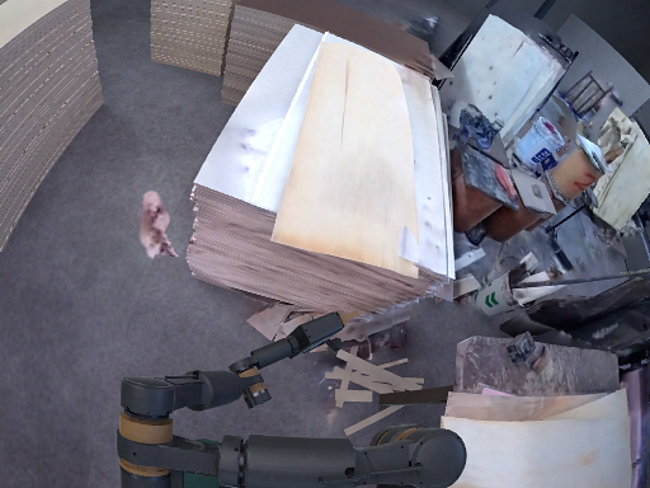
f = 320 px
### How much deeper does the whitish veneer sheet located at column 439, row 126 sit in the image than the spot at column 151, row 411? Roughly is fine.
119 centimetres

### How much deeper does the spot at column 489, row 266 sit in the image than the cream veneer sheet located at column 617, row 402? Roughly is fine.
132 centimetres

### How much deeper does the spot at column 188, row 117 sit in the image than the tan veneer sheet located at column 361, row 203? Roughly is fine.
98 centimetres

